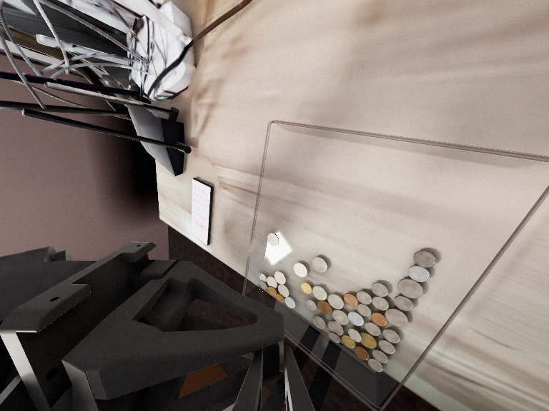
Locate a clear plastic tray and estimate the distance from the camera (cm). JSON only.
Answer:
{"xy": [378, 203], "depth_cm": 21.1}

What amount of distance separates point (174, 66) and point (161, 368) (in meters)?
0.436

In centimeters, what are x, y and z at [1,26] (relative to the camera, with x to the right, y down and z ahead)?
(-54.2, -35.6, 35.5)

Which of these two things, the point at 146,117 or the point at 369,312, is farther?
the point at 146,117

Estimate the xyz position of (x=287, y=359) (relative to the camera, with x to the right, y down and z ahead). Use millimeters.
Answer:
(6, 77, 89)

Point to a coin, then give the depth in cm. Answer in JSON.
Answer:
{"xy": [430, 259], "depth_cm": 19.1}

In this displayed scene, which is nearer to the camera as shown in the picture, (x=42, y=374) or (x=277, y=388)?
(x=42, y=374)

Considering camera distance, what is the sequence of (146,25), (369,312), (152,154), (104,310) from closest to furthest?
1. (104,310)
2. (369,312)
3. (146,25)
4. (152,154)

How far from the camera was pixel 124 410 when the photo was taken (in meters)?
0.083

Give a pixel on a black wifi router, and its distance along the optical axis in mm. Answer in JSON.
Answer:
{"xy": [170, 146], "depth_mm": 362}

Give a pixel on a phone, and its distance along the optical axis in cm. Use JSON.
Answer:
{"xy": [203, 205], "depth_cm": 41.4}

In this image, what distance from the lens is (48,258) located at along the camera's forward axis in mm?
148

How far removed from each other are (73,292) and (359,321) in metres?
0.298

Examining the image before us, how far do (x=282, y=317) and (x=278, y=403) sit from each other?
69.1 centimetres

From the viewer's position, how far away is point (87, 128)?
0.256 m

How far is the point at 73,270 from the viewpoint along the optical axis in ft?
0.361

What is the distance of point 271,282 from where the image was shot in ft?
1.108

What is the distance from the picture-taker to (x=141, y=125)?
40.6 cm

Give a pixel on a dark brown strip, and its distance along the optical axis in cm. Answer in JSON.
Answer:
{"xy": [210, 28], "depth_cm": 29.4}

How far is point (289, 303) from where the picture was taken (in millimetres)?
322

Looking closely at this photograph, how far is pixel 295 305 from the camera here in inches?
12.42

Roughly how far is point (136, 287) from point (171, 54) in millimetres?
404
